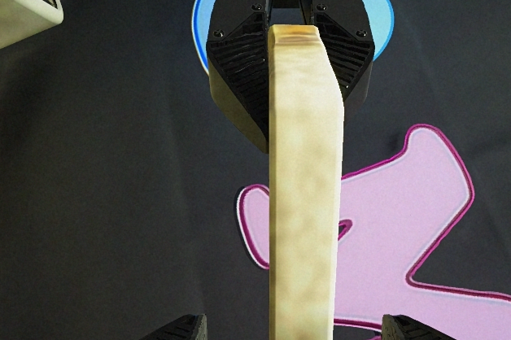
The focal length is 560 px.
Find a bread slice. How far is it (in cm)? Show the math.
Pixel: (307, 193)
Edge pixels: (269, 202), (340, 202)
Size in the image = 340 - 269 = 71 px
Physical size ≈ 1.8 cm
Depth = focal length × physical size / size in the image = 560 × 1.8 / 71 = 14.2 cm
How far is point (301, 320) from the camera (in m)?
0.157
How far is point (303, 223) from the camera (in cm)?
14.5
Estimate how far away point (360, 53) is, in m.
0.232
